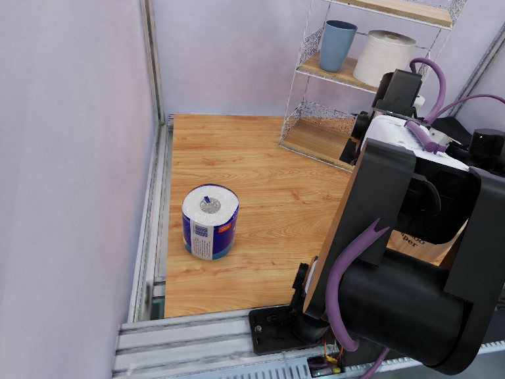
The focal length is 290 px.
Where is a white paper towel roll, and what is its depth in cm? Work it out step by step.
Pixel: (370, 71)
Endpoints: (374, 86), (394, 32)
Size in pixels = √((394 − 374)² + (86 − 32)²) = 58 px
Real size ≈ 14.2 cm
Distance = focal length × real size ÷ size in pixels = 290 × 14.2 ÷ 58 = 71.0 cm
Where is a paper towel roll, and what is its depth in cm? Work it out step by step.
Pixel: (208, 202)
Endpoints: (202, 259), (213, 184)
Size in pixels = √((213 − 202)² + (259 − 184)²) = 76 px
Real size ≈ 15.3 cm
Distance = focal length × real size ÷ size in pixels = 290 × 15.3 ÷ 76 = 58.4 cm
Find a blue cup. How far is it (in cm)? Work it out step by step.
Pixel: (340, 36)
Endpoints: (321, 43), (349, 49)
Size in pixels = √((349 − 321)² + (49 − 43)²) = 29 px
Real size ≈ 7.0 cm
Distance = focal length × real size ÷ size in pixels = 290 × 7.0 ÷ 29 = 70.0 cm
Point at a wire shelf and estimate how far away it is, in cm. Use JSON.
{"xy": [331, 141], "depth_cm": 95.7}
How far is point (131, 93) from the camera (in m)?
0.634
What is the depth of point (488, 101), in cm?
109.3
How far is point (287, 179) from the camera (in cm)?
80.4
